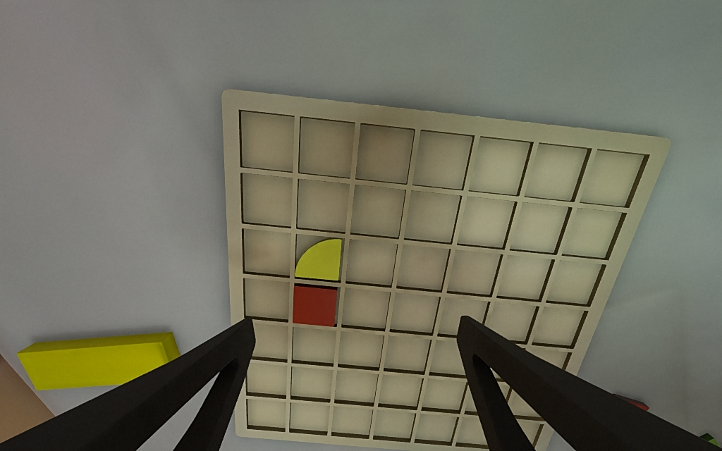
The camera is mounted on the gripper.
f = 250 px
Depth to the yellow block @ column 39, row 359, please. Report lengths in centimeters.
15.3
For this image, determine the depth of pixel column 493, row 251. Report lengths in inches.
5.4
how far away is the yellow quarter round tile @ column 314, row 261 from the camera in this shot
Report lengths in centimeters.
13.7
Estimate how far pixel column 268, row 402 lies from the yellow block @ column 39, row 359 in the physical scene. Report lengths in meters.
0.141
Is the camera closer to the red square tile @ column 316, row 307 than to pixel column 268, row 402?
Yep.
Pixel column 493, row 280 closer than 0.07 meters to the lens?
Nope.
